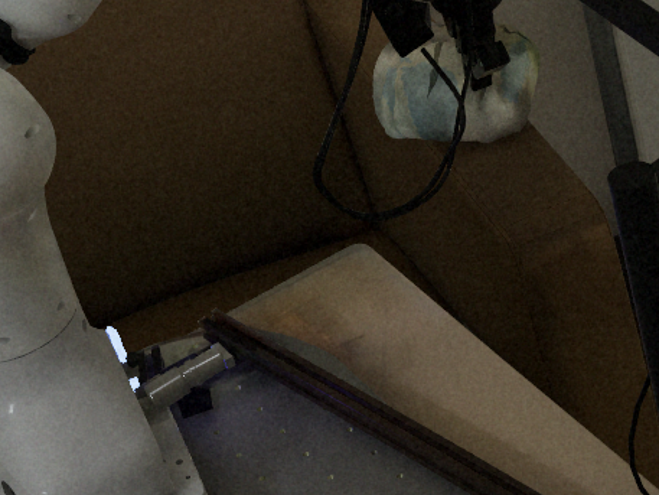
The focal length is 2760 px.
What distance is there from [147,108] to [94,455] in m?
1.008

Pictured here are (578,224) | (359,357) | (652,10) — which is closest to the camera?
(652,10)

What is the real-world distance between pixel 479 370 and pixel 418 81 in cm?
57.3

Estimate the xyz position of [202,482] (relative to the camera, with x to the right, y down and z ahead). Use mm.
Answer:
(-100, 186, 2185)

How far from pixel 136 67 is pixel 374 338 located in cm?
80.0

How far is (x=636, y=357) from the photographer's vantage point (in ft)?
8.905

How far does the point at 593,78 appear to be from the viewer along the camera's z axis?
3464mm

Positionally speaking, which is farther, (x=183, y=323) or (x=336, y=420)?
(x=183, y=323)

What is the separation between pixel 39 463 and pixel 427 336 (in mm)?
381

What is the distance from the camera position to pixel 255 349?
2.272 metres

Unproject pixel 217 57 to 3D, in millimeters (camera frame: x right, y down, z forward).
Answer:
(-124, -209, 3035)

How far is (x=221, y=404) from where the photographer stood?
7.426 ft

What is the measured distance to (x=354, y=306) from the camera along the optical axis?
2.344m

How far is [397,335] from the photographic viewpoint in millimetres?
2296

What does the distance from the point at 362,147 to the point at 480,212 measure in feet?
1.437

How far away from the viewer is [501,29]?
9.164 ft

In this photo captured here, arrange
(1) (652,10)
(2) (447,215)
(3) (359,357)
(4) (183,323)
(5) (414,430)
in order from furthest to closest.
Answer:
(4) (183,323) > (2) (447,215) > (3) (359,357) > (5) (414,430) > (1) (652,10)

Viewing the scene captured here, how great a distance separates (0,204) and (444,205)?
0.949m

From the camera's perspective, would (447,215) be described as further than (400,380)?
Yes

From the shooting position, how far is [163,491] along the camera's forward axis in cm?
208.9

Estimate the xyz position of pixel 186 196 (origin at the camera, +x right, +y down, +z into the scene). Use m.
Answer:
(-0.159, -0.056, 3.064)

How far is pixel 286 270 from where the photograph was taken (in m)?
3.089

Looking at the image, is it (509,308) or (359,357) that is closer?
(359,357)
